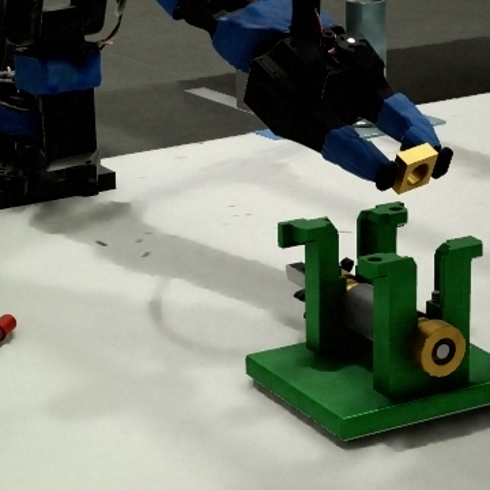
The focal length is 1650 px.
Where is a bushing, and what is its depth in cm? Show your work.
Location: (426, 330)
Edges: (427, 372), (446, 322)
Span in the image = √((446 - 427)² + (372 - 322)²) = 53 px
True span ≈ 2.5 cm
Distance = focal length · true span / span in the image = 1650 · 2.5 / 53 = 77.8 cm
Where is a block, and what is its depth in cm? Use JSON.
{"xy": [423, 159], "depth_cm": 87.3}
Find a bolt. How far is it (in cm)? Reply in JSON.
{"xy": [4, 330], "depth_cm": 88.9}
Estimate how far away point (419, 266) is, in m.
1.00
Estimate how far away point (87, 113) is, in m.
1.13
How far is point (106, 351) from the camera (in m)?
0.88
